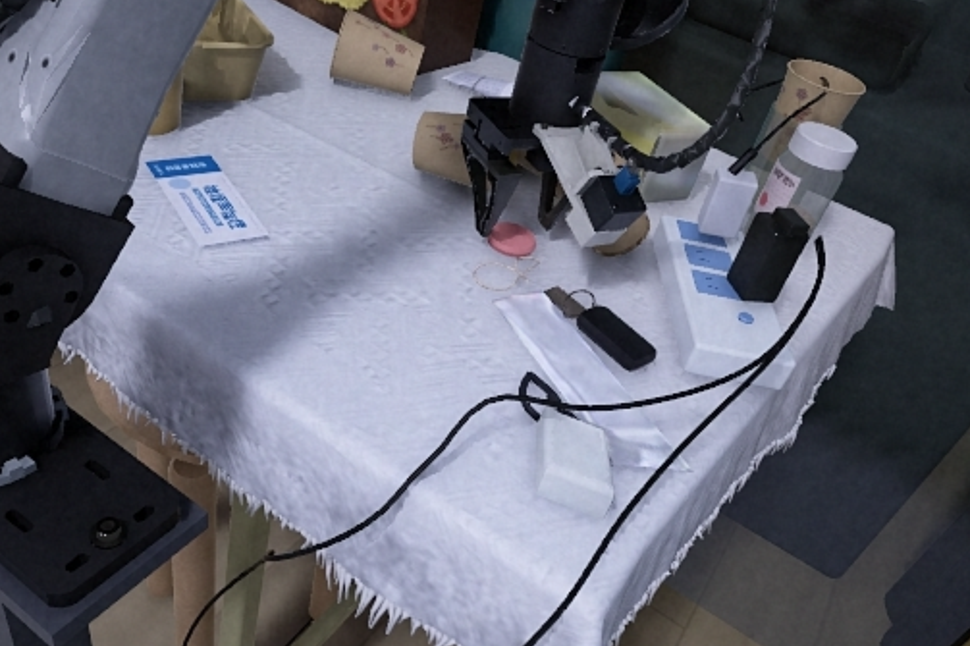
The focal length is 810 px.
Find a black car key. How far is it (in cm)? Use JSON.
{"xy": [619, 342], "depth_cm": 57.0}
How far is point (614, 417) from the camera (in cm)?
52.7
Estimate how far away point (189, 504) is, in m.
0.39
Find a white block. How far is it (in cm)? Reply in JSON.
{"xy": [579, 448], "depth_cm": 47.0}
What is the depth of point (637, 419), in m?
0.53
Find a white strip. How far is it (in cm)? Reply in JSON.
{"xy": [577, 388], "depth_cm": 54.1}
